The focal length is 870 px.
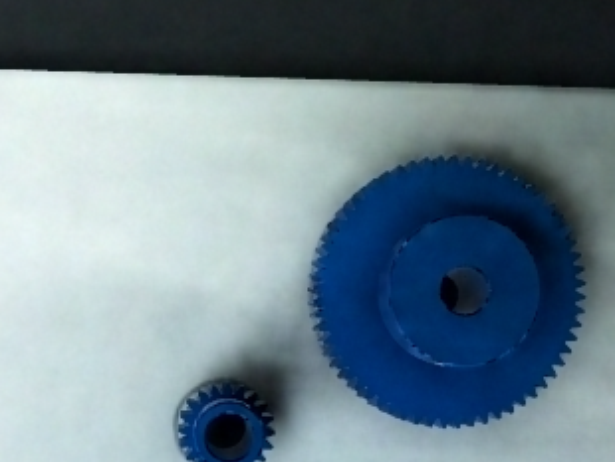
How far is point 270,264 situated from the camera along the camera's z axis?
0.695ft

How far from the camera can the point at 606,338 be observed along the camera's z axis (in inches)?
8.73

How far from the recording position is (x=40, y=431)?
19.9 centimetres

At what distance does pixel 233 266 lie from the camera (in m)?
0.21

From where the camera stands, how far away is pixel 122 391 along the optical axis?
0.665 feet

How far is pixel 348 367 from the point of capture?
202 millimetres

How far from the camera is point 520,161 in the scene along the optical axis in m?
0.22

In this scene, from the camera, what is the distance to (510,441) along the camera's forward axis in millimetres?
215

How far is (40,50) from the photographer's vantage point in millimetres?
216

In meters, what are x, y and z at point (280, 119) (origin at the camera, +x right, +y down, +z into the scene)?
(-0.007, -0.026, 0.216)
